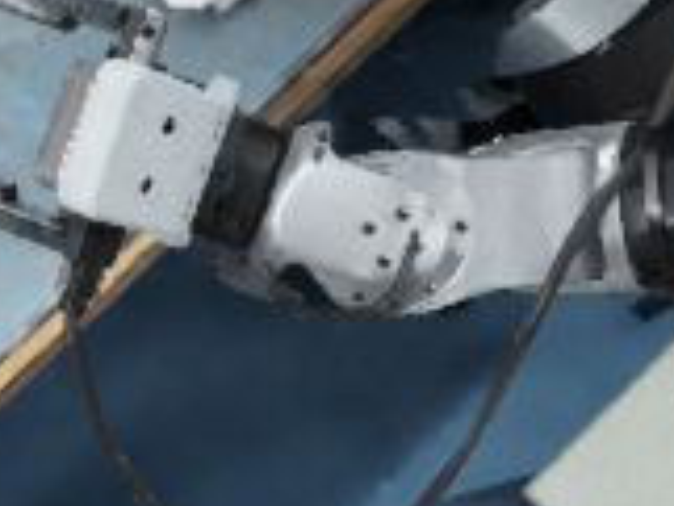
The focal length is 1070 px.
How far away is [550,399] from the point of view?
129.5 centimetres

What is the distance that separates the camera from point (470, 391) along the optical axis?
4.234ft

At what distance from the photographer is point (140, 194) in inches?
12.67

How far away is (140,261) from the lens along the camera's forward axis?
52.1 centimetres

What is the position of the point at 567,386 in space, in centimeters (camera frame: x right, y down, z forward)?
(24.2, 14.9, 130.0)

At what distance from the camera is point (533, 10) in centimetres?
66.5

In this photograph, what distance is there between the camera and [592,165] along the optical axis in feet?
1.251

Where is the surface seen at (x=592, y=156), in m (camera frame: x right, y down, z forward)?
(0.079, -0.031, 0.382)

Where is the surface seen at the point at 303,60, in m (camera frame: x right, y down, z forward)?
(-0.019, -0.096, 0.548)

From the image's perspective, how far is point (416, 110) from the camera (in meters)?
0.862

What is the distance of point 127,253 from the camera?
518 mm

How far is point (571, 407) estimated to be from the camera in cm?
129.4
